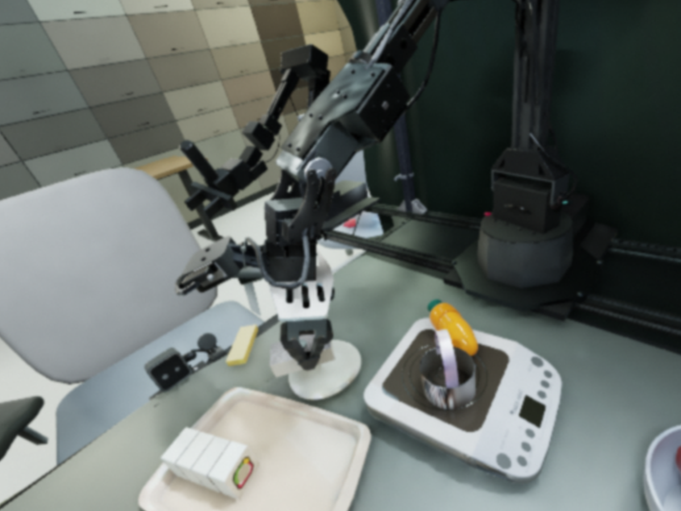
1. Depth reading at the white sushi slice located at column 186, row 437?
[A] 0.062 m
[B] 0.370 m
[C] 0.204 m
[D] 0.112 m
[B]
2. What is the depth value of the toy induction cooker located at column 519, row 395?
[A] 0.529 m
[B] 0.320 m
[B]
3. Taking depth into account, what's the distance between the white sushi slice located at column 186, row 437 and the rectangular tray located at column 323, row 461?
[A] 0.098 m
[B] 0.153 m
[B]
4. Tell me which of the rectangular tray located at column 323, row 461 and the point at column 623, row 204 is more distant from the lens.
[A] the point at column 623, row 204
[B] the rectangular tray located at column 323, row 461
[A]
5. From where this photo was taken, how far away is the point at column 588, row 433?
[A] 0.650 m
[B] 0.297 m
[B]
6. For this image, is the biscuit cutter located at column 439, row 398 less than 0.66 m away from the camera?
[A] Yes
[B] No
[A]
